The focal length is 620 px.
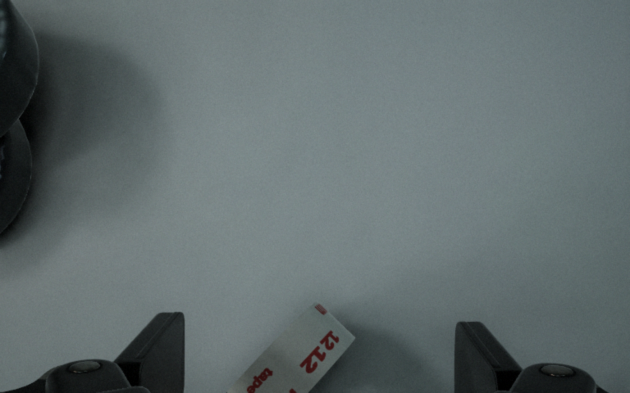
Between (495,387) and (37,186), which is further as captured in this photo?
(37,186)

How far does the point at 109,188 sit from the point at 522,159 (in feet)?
0.485

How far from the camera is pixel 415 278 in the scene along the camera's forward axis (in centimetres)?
21.3

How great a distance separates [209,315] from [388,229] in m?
0.068

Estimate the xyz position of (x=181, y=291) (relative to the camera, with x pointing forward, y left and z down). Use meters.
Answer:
(0.215, 0.046, 0.033)

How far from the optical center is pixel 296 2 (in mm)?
237

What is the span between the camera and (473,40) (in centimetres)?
23.1

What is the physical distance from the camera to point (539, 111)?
22.4 centimetres

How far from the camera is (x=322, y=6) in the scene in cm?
23.6

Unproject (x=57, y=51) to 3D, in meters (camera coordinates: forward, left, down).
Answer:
(0.236, 0.097, -0.055)

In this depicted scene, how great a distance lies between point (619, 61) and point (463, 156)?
6.8cm

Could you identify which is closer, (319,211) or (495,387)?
(495,387)

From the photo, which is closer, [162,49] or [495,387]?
[495,387]

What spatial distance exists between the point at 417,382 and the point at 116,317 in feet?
0.343

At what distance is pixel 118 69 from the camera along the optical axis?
0.766 feet

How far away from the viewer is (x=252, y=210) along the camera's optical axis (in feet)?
0.723

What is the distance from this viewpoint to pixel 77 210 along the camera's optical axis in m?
0.222
